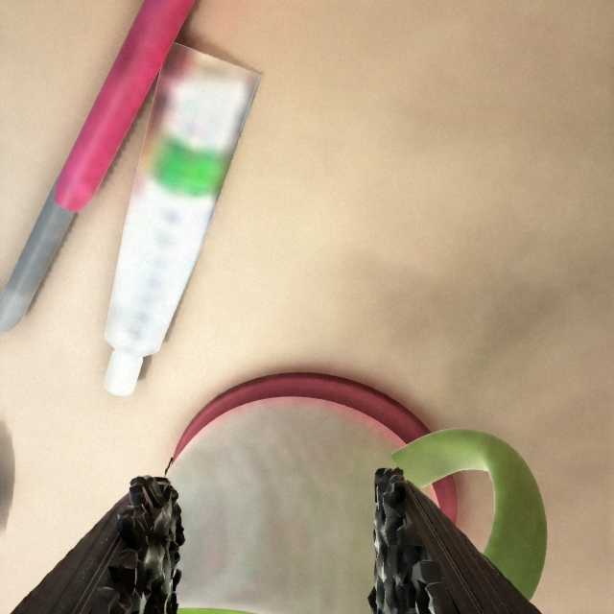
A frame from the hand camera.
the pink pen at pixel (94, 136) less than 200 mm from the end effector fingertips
yep
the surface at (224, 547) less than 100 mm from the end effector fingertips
yep
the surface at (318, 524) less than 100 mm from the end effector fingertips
yep
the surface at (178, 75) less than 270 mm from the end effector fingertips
yep
